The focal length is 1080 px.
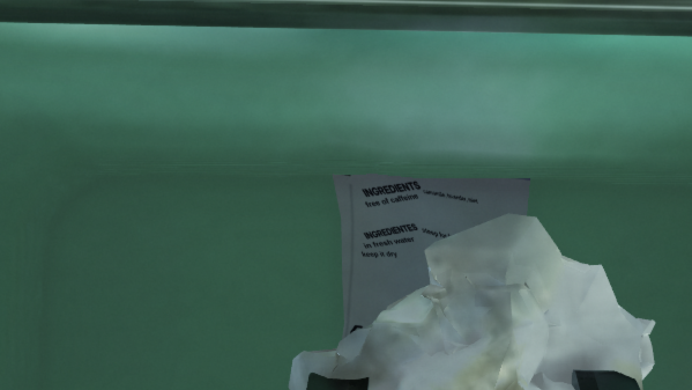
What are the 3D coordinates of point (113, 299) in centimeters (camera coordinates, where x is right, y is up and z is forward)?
(-7.3, -3.3, 34.7)

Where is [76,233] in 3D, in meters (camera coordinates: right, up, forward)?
(-0.085, -0.012, 0.350)

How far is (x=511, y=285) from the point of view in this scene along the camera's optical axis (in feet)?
0.399

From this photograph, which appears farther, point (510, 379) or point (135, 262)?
point (135, 262)

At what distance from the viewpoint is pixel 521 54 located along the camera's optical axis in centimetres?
19.5

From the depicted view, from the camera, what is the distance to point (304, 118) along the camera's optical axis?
26.3 centimetres

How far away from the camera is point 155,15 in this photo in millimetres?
142

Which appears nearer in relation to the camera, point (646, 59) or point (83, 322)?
point (646, 59)

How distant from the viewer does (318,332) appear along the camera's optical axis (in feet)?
1.117

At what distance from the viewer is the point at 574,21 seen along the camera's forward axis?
0.136 metres

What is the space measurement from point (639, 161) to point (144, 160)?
0.144 meters

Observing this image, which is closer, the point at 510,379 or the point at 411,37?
the point at 510,379

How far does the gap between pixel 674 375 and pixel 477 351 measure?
0.234 metres

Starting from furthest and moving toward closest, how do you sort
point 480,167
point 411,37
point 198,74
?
point 480,167, point 198,74, point 411,37

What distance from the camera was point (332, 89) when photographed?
23.0 centimetres

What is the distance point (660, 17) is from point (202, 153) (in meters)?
0.194

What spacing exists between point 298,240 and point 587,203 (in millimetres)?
92

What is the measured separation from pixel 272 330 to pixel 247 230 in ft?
0.106

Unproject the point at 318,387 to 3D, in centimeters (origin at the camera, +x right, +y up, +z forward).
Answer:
(-0.3, -2.2, 12.4)

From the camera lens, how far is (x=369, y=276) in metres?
0.336

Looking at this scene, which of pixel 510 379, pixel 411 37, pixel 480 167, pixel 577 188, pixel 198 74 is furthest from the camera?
pixel 577 188

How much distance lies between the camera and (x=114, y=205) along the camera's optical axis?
35.0 centimetres

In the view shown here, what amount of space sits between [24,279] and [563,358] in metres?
0.241
